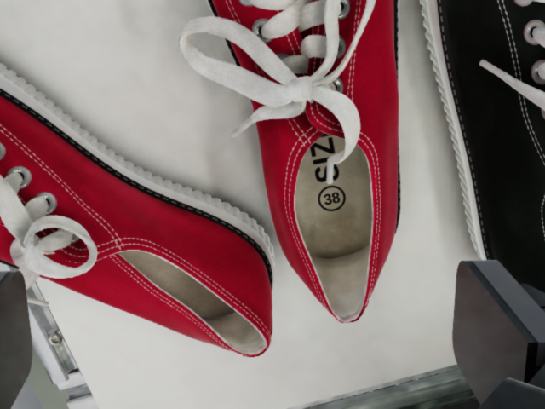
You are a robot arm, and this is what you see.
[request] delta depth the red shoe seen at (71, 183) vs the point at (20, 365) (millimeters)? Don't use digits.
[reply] one hundred seventy-eight millimetres
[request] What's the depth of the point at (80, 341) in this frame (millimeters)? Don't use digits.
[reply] four hundred fifteen millimetres
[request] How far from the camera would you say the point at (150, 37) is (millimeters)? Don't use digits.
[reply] three hundred forty-seven millimetres
